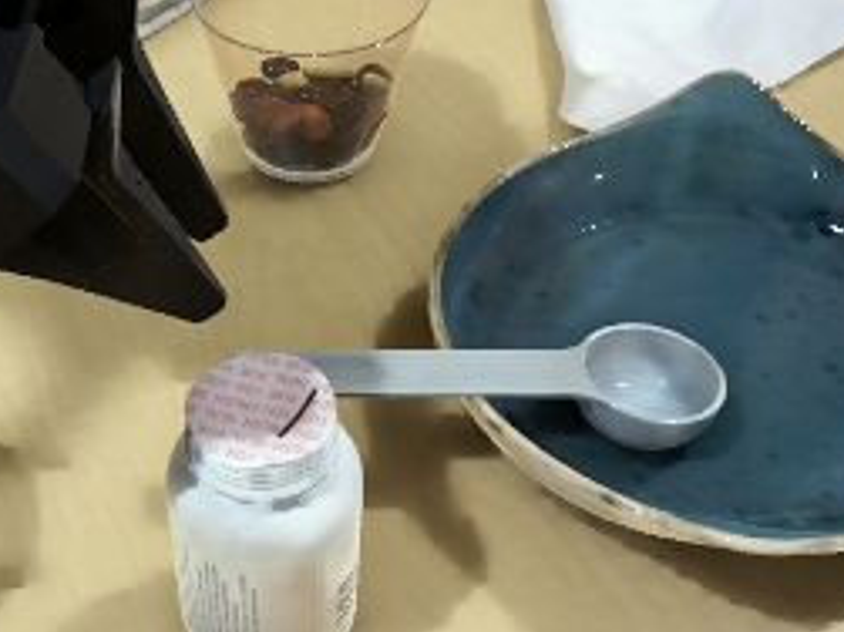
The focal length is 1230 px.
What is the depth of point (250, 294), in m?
0.447
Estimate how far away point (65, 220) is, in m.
0.291
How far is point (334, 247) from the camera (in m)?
0.462
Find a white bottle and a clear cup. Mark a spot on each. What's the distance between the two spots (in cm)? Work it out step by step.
White bottle: at (233, 465), depth ~ 28.2 cm
Clear cup: at (274, 38), depth ~ 50.4 cm
Offset across the image ~ 16.9 cm
Depth offset = 50.4 - 28.2 = 22.2 cm
Straight-line distance = sqrt(offset across the image**2 + depth offset**2) = sqrt(16.9**2 + 22.2**2) = 27.9 cm
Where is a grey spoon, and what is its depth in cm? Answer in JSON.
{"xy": [637, 378], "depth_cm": 39.0}
